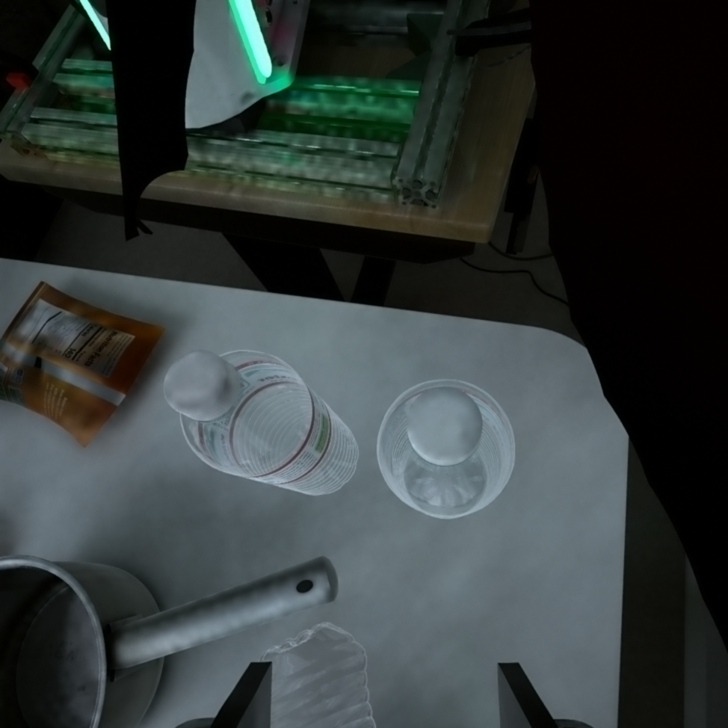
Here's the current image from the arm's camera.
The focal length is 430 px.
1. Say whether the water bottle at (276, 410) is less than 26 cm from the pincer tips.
yes
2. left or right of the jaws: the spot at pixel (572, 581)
For the spot at pixel (572, 581), it's right.
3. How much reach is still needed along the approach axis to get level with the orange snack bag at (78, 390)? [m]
About 0.201 m.
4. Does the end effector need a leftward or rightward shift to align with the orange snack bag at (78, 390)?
Left, as far as I can tell.
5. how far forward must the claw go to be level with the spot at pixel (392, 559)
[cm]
Around 17.1 cm forward.
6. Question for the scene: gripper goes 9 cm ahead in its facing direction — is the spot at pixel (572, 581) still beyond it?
yes
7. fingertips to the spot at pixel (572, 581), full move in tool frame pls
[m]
You'd move 0.133 m right, 0.015 m down and 0.152 m forward.
